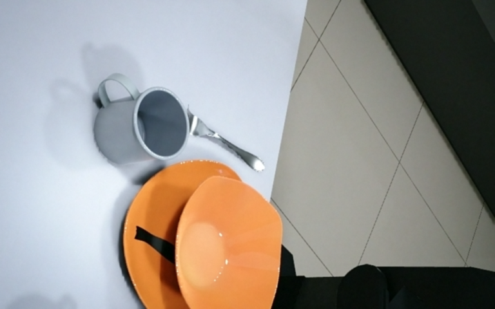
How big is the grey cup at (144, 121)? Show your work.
True span ≈ 11.4 cm
Opposite edges: (96, 116), (189, 126)
Span in pixels = √((189 − 96)² + (126 − 116)²) = 94 px
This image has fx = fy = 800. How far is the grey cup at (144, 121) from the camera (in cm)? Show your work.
Depth = focal length × true span ÷ span in pixels = 800 × 11.4 ÷ 94 = 97.0 cm
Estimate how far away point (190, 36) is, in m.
1.125
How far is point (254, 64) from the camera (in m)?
1.223
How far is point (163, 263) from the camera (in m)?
1.028
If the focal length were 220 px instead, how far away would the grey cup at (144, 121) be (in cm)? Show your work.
Depth = focal length × true span ÷ span in pixels = 220 × 11.4 ÷ 94 = 26.7 cm
